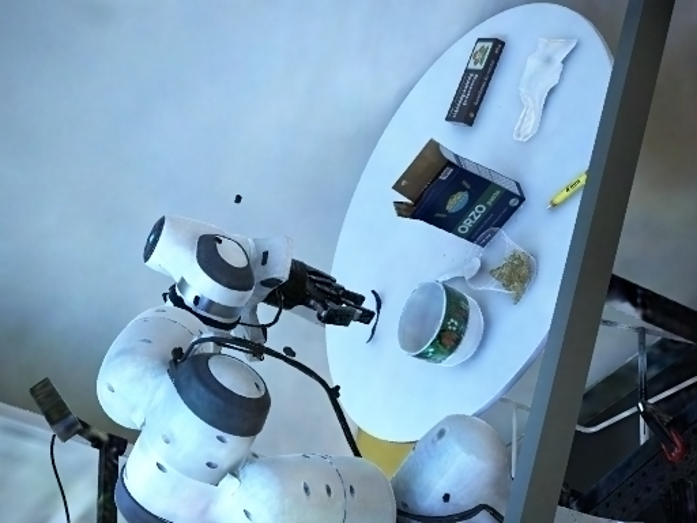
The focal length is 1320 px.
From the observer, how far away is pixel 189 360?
1381mm

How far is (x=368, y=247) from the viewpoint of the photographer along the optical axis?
2.393 m

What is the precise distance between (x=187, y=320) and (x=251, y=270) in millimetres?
244

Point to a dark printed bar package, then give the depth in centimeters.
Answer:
(466, 116), 222.0 centimeters

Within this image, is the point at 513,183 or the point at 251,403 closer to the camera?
the point at 251,403

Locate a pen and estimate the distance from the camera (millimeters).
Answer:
(554, 203), 1931 millimeters

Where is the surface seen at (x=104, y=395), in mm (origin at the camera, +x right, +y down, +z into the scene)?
(-265, 145, 1434)

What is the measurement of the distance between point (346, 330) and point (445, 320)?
45.1 cm

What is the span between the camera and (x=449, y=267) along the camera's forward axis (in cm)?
213.2

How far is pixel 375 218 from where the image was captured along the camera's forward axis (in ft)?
7.905

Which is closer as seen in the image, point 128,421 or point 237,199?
point 128,421

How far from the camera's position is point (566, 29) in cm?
208.4

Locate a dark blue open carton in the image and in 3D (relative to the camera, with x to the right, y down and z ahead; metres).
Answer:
[467,199], at (0.180, -0.094, 1.998)

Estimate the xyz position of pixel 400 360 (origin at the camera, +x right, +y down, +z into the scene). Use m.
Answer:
(0.086, 0.161, 2.160)

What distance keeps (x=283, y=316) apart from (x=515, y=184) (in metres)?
0.941

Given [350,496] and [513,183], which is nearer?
[350,496]

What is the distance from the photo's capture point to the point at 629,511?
1.815m

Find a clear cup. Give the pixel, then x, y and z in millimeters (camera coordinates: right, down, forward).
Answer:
(522, 268), at (250, 11, 1904)

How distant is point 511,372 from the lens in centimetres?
189.2

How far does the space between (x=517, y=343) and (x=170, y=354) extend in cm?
63.0

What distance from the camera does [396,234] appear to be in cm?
231.9
